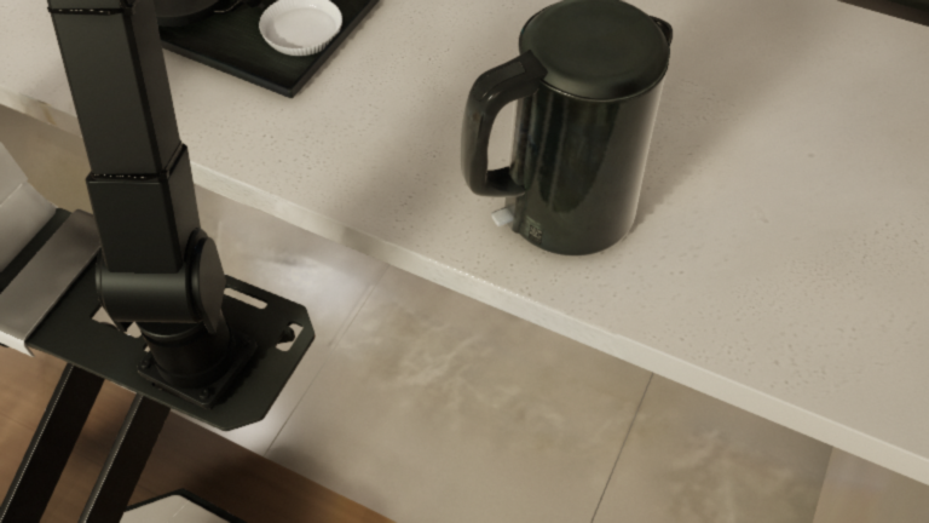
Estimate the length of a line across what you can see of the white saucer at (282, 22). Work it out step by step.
Physical span ≈ 10.0 cm
Edges: (258, 27), (340, 27)
Apparent span = 340 − 258 = 82 px
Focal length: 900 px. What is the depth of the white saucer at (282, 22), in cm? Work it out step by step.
Depth = focal length × physical span / apparent span = 900 × 10.0 / 82 = 109.8 cm
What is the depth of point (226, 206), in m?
2.069
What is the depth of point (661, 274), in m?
0.921
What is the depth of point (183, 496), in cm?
143.3
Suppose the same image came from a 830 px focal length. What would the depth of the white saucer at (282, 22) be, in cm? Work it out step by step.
Depth = focal length × physical span / apparent span = 830 × 10.0 / 82 = 101.2 cm
